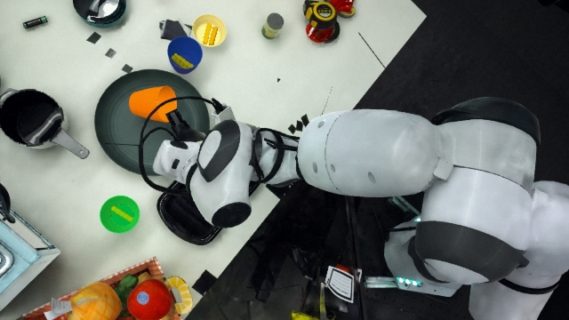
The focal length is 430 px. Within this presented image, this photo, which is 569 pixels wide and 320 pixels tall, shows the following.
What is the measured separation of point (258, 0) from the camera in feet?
3.721

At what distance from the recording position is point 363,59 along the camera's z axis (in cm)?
119.7

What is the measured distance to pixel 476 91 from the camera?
224.2cm

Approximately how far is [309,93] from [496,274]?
30.08 inches

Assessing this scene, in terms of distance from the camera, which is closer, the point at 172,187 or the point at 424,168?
the point at 424,168

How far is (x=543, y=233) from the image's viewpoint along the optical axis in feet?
1.584

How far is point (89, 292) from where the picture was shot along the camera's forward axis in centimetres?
78.5

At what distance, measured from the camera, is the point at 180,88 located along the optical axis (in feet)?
3.375

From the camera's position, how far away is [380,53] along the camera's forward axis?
121.5 cm

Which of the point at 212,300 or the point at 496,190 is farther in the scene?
the point at 212,300

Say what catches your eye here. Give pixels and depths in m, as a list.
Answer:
- green cup (116, 223): 0.960 m
- red tomato (155, 292): 0.838 m
- blue cup (183, 50): 1.038 m
- black saucepan (26, 110): 0.936 m

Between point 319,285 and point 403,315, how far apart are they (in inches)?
9.17

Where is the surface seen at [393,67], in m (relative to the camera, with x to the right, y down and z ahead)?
(0.534, -0.456, 2.121)

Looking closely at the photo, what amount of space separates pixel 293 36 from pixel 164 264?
0.661 m

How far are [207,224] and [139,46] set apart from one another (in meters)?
0.453

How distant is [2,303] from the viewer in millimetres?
791

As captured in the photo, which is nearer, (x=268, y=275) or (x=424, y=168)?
(x=424, y=168)

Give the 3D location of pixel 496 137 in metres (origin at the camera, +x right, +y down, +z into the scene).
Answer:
(0.231, -0.025, 0.470)
